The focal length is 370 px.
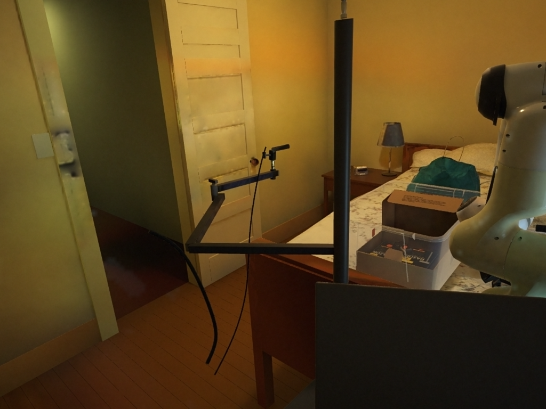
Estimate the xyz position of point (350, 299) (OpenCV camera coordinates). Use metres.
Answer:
(0.112, 0.137, 0.535)

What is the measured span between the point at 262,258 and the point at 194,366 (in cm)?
98.1

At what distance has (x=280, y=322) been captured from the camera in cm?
149.8

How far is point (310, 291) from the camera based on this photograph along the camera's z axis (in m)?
1.336

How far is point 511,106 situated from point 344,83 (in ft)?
1.047

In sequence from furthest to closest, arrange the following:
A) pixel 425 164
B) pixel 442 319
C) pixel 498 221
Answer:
pixel 425 164 > pixel 498 221 > pixel 442 319

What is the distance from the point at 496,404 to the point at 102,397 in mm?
1927

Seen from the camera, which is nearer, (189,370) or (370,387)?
(370,387)

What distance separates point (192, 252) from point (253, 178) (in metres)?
0.486

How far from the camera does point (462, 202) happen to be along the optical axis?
1.407m

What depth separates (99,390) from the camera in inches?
75.71

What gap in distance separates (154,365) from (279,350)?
89.9 cm

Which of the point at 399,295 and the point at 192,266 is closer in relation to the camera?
the point at 399,295

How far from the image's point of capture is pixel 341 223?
77.4 cm

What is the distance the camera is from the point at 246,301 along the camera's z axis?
102.50 inches

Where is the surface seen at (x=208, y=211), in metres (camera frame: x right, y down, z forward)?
(-0.183, 0.020, 1.049)

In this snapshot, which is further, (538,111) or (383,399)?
(538,111)

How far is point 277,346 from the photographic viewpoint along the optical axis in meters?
1.557

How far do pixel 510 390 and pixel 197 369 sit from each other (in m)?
1.803

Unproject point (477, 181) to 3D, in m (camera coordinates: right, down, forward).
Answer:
(0.850, -0.096, 1.542)

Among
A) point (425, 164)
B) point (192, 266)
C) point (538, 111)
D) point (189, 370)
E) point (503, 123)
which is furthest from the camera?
point (425, 164)

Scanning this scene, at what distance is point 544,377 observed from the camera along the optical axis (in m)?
0.497

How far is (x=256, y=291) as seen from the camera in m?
1.543
